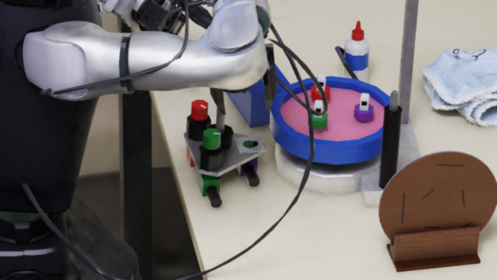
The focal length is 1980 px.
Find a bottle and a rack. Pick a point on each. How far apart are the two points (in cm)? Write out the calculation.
Bottle: pixel (355, 69), depth ≈ 267.9 cm
Rack: pixel (413, 247), depth ≈ 236.9 cm
Difference across the image ≈ 23.1 cm
Depth difference = 267.9 − 236.9 = 31.0 cm
Distance = √(difference across the image² + depth difference²) = √(23.1² + 31.0²) = 38.7 cm
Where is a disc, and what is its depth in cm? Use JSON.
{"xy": [424, 191], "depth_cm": 233.4}
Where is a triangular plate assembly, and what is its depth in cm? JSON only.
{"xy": [206, 147], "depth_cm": 244.5}
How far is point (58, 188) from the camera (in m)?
2.359
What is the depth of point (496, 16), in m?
2.869
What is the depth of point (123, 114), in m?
3.194
